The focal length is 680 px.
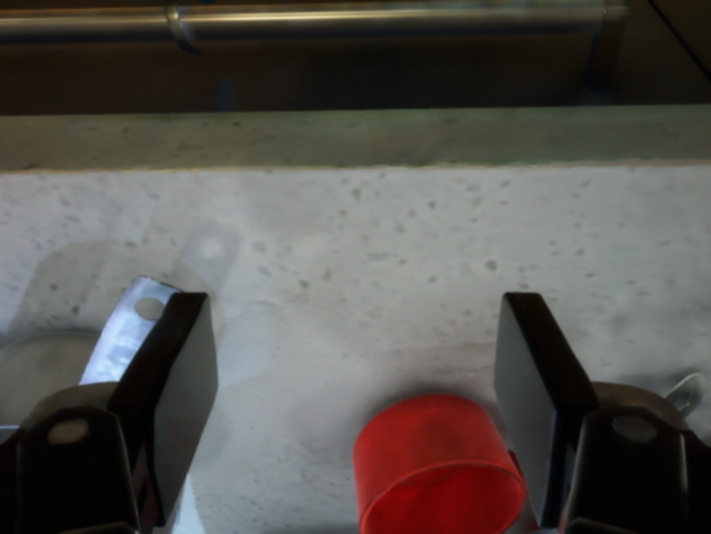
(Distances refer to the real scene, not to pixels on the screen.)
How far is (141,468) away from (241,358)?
0.540 ft

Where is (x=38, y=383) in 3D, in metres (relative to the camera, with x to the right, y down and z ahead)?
(-0.104, 0.038, 0.222)

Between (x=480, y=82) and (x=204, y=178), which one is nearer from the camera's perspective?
(x=204, y=178)

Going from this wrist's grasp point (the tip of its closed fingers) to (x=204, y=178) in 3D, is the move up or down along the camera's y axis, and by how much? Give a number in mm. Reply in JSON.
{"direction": "up", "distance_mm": 37}

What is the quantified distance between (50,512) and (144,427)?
0.074 feet

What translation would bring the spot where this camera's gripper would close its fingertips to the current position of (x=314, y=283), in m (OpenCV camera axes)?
(-0.014, -0.005, 0.096)

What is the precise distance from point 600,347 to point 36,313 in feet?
0.663

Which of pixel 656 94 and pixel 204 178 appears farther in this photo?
pixel 656 94

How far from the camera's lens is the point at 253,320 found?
24.0 cm

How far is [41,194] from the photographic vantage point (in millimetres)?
206

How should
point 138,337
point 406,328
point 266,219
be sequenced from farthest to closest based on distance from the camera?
1. point 406,328
2. point 266,219
3. point 138,337

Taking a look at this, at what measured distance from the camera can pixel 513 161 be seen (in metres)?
0.196

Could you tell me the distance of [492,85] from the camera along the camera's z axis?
26.5 centimetres

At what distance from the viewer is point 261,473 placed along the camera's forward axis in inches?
12.03

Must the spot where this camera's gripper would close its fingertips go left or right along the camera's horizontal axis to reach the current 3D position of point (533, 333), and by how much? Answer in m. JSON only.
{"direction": "right", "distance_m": 0.028}

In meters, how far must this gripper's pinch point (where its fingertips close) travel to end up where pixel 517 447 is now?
0.038

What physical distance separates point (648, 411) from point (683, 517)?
1.8 cm

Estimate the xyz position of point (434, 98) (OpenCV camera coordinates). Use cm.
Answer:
(3.0, -6.4, 25.8)

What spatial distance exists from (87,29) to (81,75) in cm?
4.5

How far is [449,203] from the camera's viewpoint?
203 mm

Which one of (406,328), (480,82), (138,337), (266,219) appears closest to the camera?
(138,337)

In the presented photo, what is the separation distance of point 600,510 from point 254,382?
0.204 m

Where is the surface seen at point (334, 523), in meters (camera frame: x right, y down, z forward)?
(-0.010, 0.126, 0.334)

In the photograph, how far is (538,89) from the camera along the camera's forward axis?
260 millimetres

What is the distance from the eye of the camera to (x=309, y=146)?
0.676ft

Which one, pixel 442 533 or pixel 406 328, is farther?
pixel 442 533

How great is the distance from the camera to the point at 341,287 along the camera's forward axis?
8.96 inches
